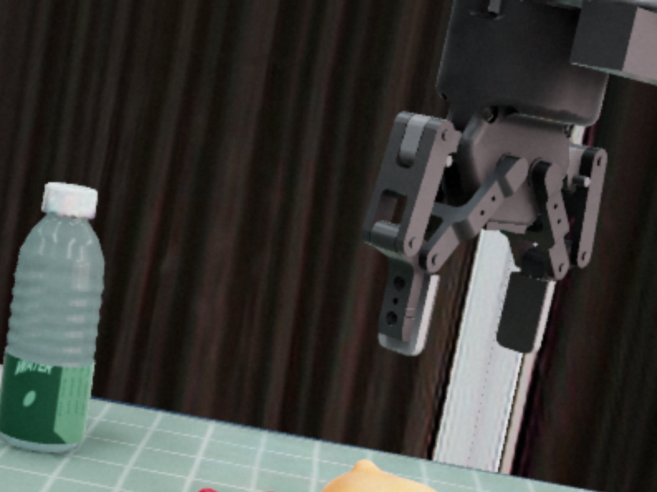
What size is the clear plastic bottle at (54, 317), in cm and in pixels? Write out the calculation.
Physical size: about 14.6 cm
Endpoints: (37, 450), (67, 217)
Apparent size = sqrt((67 - 37)^2 + (450 - 217)^2) = 235 px
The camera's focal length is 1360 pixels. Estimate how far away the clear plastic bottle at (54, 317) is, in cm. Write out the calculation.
Distance from the camera = focal length * physical size / apparent size = 1360 * 14.6 / 235 = 84.5 cm
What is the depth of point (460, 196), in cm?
60.8
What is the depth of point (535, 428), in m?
1.192
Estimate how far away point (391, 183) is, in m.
0.582
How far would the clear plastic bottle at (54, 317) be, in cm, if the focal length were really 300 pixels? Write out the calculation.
Distance from the camera = focal length * physical size / apparent size = 300 * 14.6 / 235 = 18.6 cm
